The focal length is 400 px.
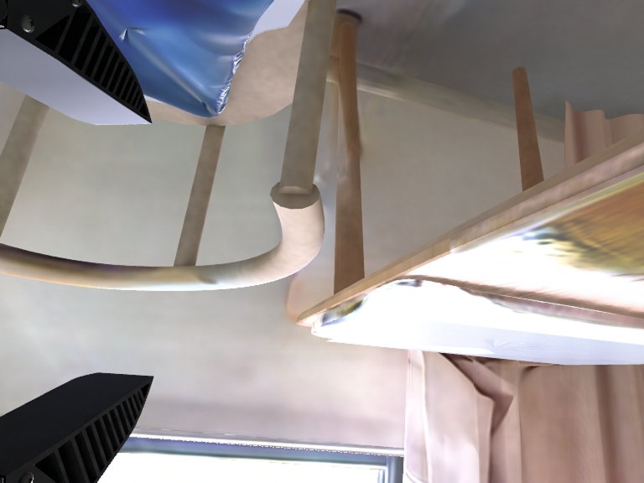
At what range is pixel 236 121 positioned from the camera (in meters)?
0.666

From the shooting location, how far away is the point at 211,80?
0.514 meters

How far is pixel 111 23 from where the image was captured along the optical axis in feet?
1.409

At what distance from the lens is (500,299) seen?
34.5cm

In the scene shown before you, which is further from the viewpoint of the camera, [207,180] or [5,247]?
[207,180]

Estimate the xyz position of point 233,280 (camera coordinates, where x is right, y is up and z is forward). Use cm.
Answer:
(-12.6, -5.6, 56.9)

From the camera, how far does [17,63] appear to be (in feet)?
0.356

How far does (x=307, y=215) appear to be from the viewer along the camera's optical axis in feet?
1.236

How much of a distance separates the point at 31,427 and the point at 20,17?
107 millimetres

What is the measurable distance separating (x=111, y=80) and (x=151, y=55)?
411 millimetres

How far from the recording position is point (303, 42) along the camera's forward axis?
16.35 inches

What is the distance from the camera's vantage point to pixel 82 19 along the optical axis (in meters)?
0.118

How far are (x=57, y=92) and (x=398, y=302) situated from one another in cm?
34.3

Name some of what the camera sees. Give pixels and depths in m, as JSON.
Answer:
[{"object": "wooden chair", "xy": [274, 62], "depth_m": 0.528}, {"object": "white flat package", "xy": [605, 354], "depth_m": 0.491}]

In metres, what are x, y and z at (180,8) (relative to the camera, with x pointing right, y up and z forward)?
(-0.137, 0.226, 0.387)

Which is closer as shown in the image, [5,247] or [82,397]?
[82,397]

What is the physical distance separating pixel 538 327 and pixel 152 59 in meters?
0.529

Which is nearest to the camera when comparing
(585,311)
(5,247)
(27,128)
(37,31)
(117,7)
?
(37,31)
